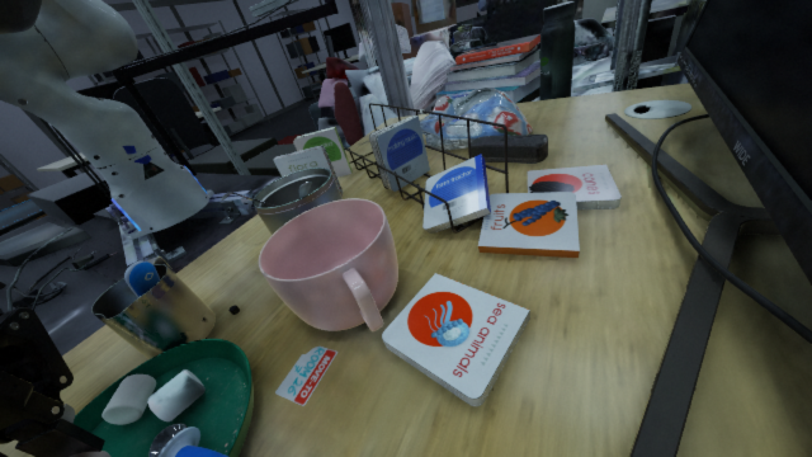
Find the true width of the white book near [467, 335]. Answer in cm. Tell me briefly.
10.0 centimetres wide.
Is it the small steel jug near [170, 323] or the white marshmallow near [169, 405] that's farther from the camera? Tell me briefly.
Probably the small steel jug.
Quick check: width of the large pink container near [315, 255]? Answer in cm. Tell me briefly.
13.1 centimetres or so.
Which one is closer up, the large pink container near [315, 255] or the white book near [467, 335]? Tell me briefly.
Going with the white book.
Estimate the distance that separates the large pink container near [315, 255] and the white book near [467, 335]. Answer in cm. Tell me briefly.
Around 20.2 centimetres.
